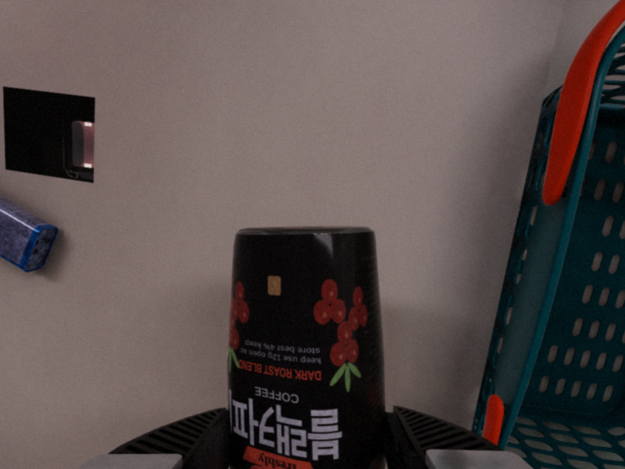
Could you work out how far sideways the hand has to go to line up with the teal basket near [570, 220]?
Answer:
Probably 14.1 cm right.
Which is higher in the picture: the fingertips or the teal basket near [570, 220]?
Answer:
In the picture, the teal basket near [570, 220] appears higher than the fingertips.
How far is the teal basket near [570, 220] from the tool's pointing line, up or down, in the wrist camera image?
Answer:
Just 10.5 cm up.
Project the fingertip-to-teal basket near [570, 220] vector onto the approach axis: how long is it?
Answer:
Still 1.7 cm.
